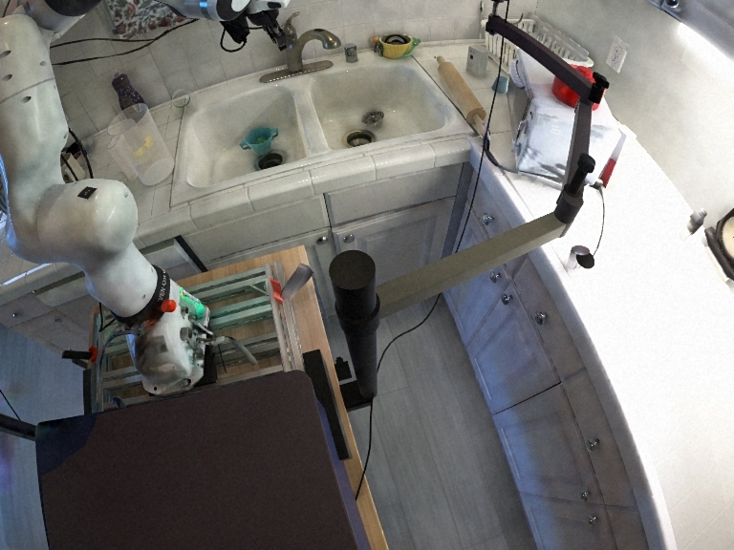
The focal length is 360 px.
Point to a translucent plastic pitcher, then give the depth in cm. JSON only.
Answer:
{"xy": [141, 150], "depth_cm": 75.5}

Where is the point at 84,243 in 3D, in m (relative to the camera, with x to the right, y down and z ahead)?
(-0.339, -0.037, 0.336)

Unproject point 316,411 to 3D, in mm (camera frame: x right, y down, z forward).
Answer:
(-63, 171, 425)

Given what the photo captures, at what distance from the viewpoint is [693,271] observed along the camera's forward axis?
2.161ft

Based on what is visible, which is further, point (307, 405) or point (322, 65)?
point (322, 65)

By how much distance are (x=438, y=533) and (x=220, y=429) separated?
3.977 feet

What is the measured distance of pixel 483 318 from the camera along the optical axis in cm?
116.6

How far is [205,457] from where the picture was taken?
0.391m

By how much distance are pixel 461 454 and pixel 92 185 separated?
1479mm

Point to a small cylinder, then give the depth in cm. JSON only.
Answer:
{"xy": [578, 260], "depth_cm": 63.5}

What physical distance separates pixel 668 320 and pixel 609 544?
56.7cm

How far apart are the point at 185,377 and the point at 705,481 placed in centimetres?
109.7

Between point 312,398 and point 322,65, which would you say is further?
point 322,65

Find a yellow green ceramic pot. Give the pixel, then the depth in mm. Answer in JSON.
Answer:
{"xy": [393, 51], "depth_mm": 1075}

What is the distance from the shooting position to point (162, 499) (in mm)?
357

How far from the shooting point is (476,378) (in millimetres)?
1468

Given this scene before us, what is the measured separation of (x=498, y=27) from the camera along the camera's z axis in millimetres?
496

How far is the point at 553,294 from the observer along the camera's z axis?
27.03 inches

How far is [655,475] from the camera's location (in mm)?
450

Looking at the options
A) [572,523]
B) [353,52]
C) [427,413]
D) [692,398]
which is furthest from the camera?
[427,413]
